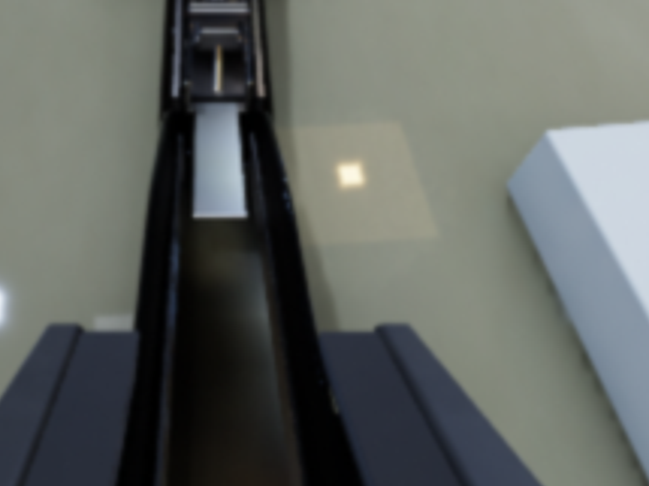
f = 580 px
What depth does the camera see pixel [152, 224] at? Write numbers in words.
eighty-eight millimetres
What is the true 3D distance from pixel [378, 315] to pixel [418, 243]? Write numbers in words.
twenty-one millimetres
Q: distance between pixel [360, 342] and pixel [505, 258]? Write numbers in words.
seventy-four millimetres
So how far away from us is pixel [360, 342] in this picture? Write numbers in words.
seventy-seven millimetres
